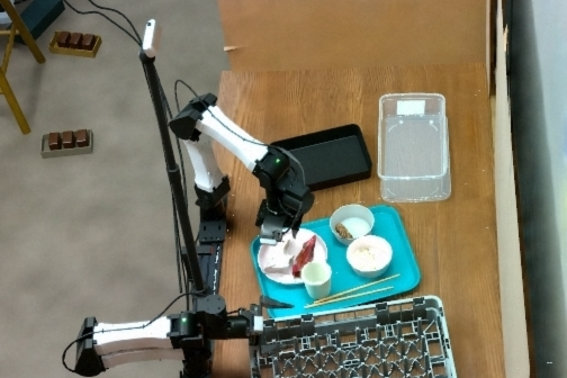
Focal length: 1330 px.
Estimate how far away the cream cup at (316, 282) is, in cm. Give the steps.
True span ≈ 9.9 cm
Opposite edges: (316, 261), (316, 299)
Apparent span = 299 − 261 = 38 px
Distance = focal length × true span / apparent span = 1330 × 9.9 / 38 = 346.5 cm
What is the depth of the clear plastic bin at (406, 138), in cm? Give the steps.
True span ≈ 19.0 cm
Opposite edges: (378, 145), (446, 145)
Apparent span = 446 − 378 = 68 px
Distance = focal length × true span / apparent span = 1330 × 19.0 / 68 = 371.6 cm
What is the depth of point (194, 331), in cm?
316.7
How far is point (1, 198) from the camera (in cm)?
471.3
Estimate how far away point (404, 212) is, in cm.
365.8
